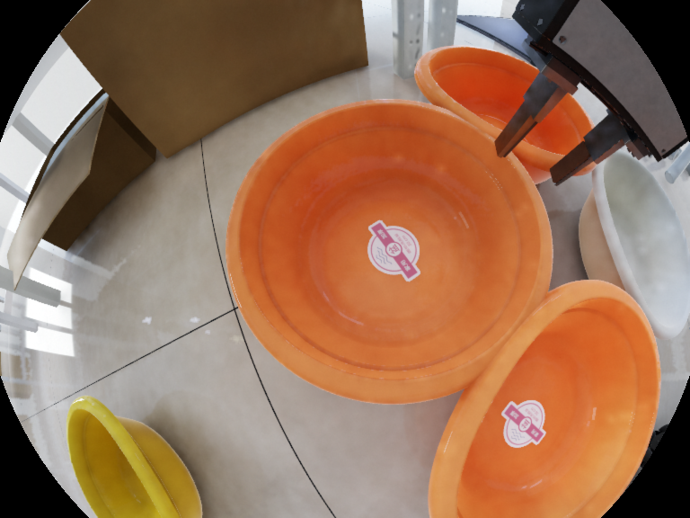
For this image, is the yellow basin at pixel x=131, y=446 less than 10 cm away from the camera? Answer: No.
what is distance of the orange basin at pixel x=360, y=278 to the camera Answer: 29.7 cm.
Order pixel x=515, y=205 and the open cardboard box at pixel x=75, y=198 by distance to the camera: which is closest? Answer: Pixel x=515, y=205.
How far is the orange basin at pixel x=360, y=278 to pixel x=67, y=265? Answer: 86.9 cm.
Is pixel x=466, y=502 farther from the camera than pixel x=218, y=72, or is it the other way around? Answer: Pixel x=218, y=72.
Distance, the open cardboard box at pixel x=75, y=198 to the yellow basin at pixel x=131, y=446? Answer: 63.4 cm.
